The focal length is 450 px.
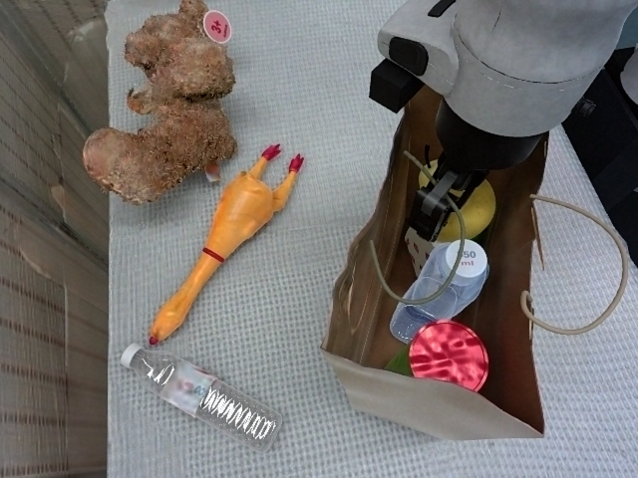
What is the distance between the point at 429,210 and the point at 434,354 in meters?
0.121

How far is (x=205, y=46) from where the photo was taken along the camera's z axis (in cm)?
56.0

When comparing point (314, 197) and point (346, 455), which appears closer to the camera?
point (346, 455)

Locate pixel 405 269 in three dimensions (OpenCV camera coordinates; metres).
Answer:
(0.120, 0.042, 0.621)

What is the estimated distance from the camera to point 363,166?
693 millimetres

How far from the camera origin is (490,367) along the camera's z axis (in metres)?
0.407

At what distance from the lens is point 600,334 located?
0.582 metres

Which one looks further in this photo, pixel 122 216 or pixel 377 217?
pixel 122 216

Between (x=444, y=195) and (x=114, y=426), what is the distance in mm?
476

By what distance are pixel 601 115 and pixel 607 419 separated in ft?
1.721

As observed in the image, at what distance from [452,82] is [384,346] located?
1.263 feet

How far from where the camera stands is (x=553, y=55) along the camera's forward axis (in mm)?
224

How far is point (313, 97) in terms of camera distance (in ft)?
2.468

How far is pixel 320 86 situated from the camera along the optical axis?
2.501 ft

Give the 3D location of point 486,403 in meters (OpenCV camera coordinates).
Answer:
(0.110, 0.108, 0.292)

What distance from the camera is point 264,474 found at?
519 millimetres

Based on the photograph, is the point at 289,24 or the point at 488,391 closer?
the point at 488,391
